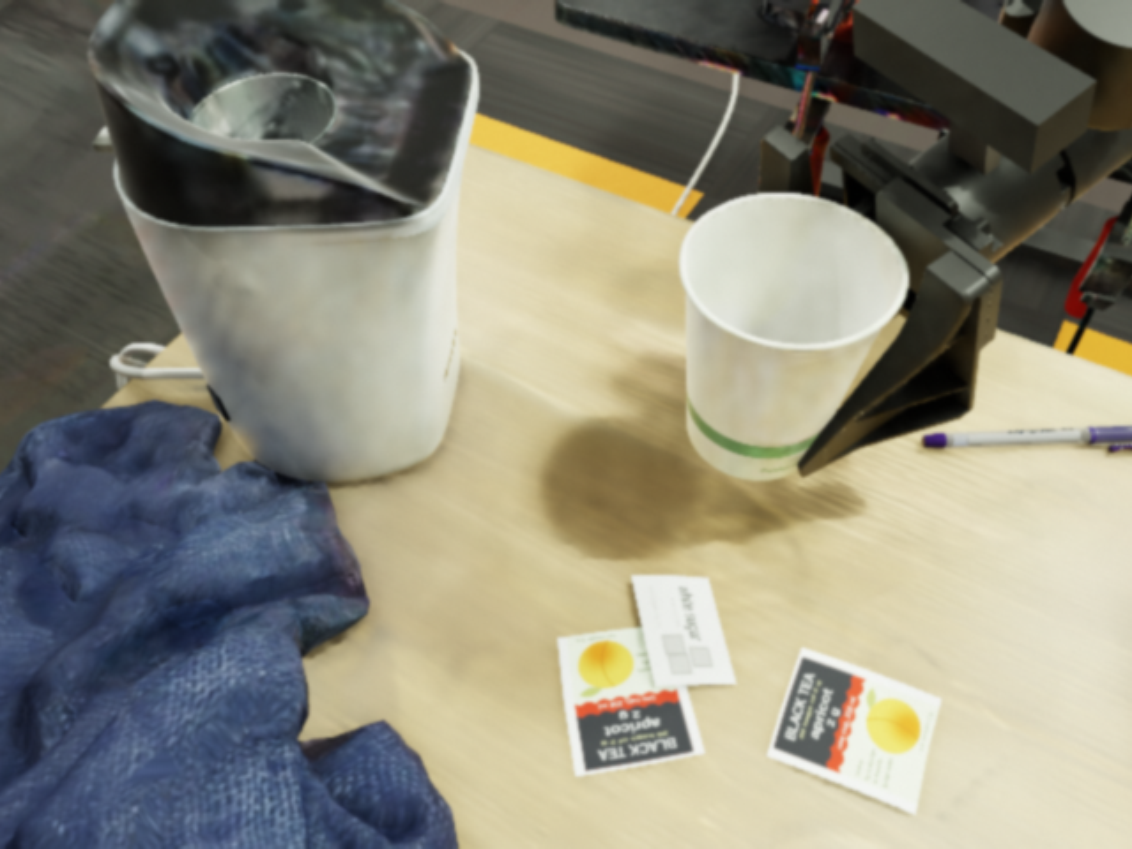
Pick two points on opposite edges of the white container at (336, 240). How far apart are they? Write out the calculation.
Physical size ≈ 13.4 cm
Endpoints: (140, 240), (455, 240)
Apparent size = 455 - 140 = 315 px
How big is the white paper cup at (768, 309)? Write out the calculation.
Physical size ≈ 12.2 cm
Endpoints: (689, 439), (834, 203)
Apparent size = √((834 - 689)² + (439 - 203)²) = 277 px
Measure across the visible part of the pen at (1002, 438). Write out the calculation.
Physical size ≈ 9.0 cm
Endpoints: (921, 441), (1096, 435)
Apparent size = √((1096 - 921)² + (441 - 435)²) = 175 px
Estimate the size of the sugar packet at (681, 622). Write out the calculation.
Physical size ≈ 5.6 cm
Endpoints: (671, 574), (695, 684)
Apparent size = √((695 - 671)² + (684 - 574)²) = 113 px
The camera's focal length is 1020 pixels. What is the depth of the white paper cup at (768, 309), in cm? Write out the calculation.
Depth = focal length × physical size / apparent size = 1020 × 12.2 / 277 = 44.9 cm
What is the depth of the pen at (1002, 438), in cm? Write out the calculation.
Depth = focal length × physical size / apparent size = 1020 × 9.0 / 175 = 52.5 cm
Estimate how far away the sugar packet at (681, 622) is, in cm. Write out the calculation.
Depth = focal length × physical size / apparent size = 1020 × 5.6 / 113 = 50.5 cm
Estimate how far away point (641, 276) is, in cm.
63.9
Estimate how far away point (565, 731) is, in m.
0.461
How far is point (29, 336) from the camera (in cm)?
165.1
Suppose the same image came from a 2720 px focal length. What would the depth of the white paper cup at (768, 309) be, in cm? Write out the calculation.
Depth = focal length × physical size / apparent size = 2720 × 12.2 / 277 = 119.8 cm
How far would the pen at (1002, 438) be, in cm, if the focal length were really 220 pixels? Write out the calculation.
Depth = focal length × physical size / apparent size = 220 × 9.0 / 175 = 11.3 cm
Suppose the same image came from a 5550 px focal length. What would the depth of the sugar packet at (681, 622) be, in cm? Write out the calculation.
Depth = focal length × physical size / apparent size = 5550 × 5.6 / 113 = 275.0 cm
